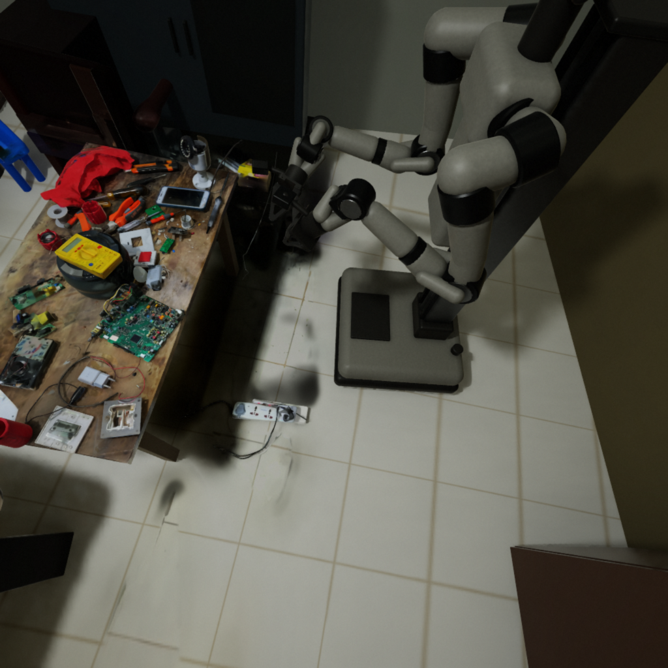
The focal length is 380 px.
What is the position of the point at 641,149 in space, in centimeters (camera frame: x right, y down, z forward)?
(115.8, -69.6, 143.9)

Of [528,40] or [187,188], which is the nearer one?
[528,40]

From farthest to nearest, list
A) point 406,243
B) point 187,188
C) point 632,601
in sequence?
point 187,188 > point 632,601 > point 406,243

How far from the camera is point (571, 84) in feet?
2.076

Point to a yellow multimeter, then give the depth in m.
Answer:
(109, 259), 0.949 m

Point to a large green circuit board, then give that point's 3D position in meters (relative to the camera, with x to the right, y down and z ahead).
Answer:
(136, 326), at (-0.528, -0.020, 1.024)

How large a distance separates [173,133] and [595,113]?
156.0cm

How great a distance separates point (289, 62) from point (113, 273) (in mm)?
966

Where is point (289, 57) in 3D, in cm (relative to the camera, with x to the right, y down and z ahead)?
(-15.5, -96.1, 132.7)

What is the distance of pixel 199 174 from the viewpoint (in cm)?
121.9

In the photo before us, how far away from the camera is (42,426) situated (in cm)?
90.1

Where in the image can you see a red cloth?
(111, 161)

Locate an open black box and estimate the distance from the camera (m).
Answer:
[19, 369], 0.923 m

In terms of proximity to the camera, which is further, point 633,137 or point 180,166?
point 633,137

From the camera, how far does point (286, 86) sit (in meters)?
1.420

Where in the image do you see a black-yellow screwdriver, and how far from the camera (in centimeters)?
(135, 190), 118.4 centimeters

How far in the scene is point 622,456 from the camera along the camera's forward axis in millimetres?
1445

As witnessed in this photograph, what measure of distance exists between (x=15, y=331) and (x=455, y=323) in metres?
1.389

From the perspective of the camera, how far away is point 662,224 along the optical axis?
1.336m

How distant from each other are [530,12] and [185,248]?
0.974 meters

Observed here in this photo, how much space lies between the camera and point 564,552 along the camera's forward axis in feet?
3.599

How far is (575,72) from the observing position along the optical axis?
2.127 feet
